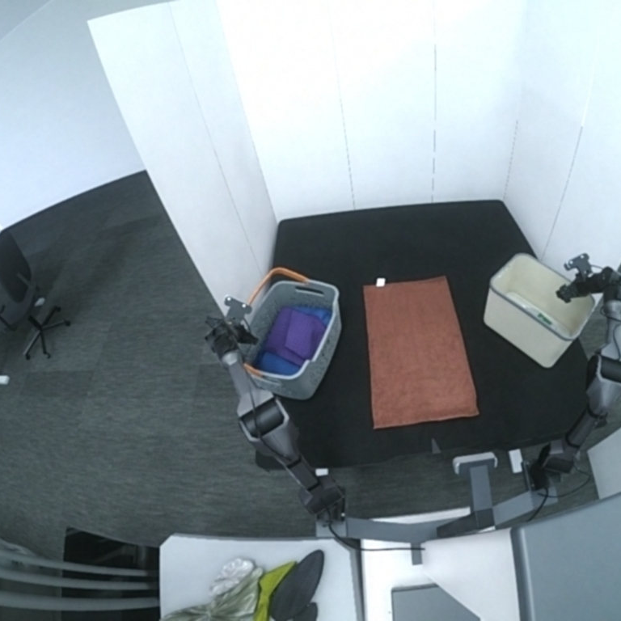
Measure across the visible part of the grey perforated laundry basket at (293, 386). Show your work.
Actual span ≈ 30.2 cm
Opposite edges: (249, 320), (333, 350)
Apparent span = √((333 − 249)² + (350 − 320)²) = 89 px
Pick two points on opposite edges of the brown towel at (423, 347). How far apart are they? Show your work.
Actual span ≈ 33.6 cm
Opposite edges: (369, 355), (463, 342)
Apparent span = √((463 − 369)² + (355 − 342)²) = 95 px
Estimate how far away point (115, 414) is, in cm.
195.9
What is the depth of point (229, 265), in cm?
114.5
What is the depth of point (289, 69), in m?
1.184
